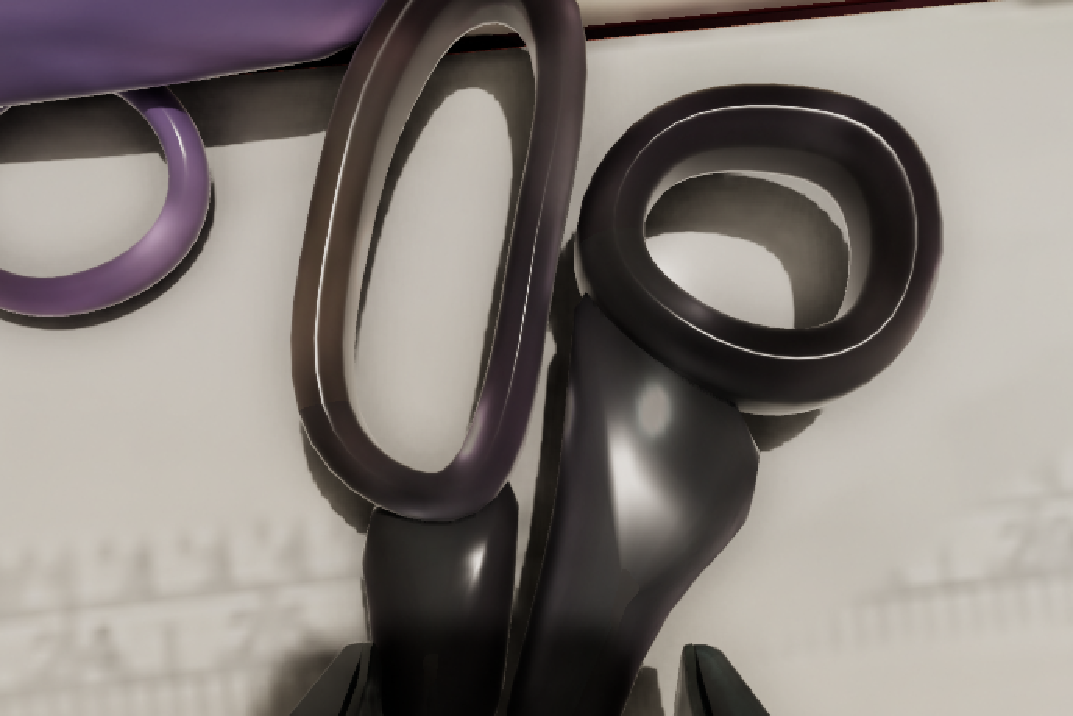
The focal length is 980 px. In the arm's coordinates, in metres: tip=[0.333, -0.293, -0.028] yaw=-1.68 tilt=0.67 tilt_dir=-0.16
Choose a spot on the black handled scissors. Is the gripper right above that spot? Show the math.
Black handled scissors: at (440, 535)
Going straight down, the gripper lands at: (523, 684)
Offset right in the image ≈ -0.010 m
Offset up in the image ≈ 0.018 m
Image right, in the arm's axes = (cos(yaw), sin(yaw)) = (cos(-1.68), sin(-1.68)) = (-0.109, -0.994)
Image up, in the arm's axes = (-sin(yaw), cos(yaw)) = (0.994, -0.109)
Move = offset right × image right + offset up × image up = -0.010 × (-0.109, -0.994) + 0.018 × (0.994, -0.109) = (0.019, 0.008) m
Target = tip + move = (0.333, -0.293) + (0.019, 0.008) = (0.352, -0.285) m
Distance to move = √(0.019² + 0.008²) = 0.021 m
Lined up (within 0.02 m)? 0.021 ≥ 0.02, so no
